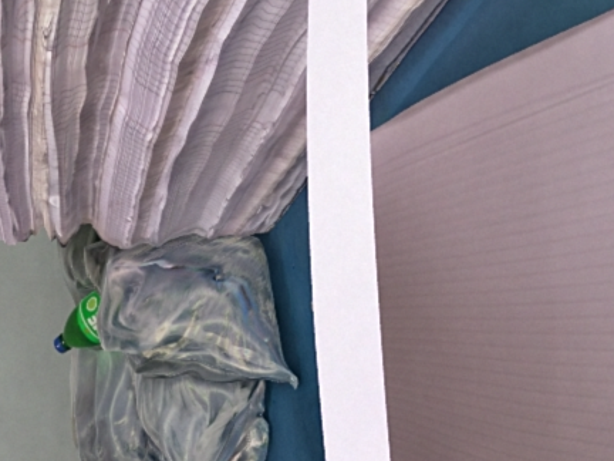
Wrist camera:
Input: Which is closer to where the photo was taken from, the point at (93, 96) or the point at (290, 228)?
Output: The point at (93, 96)
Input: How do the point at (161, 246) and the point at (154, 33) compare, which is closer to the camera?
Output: The point at (154, 33)
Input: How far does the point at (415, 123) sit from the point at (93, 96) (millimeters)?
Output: Roughly 263 mm
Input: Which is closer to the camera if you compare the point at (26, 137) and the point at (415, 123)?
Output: The point at (415, 123)
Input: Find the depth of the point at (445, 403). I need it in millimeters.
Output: Roughly 338 mm
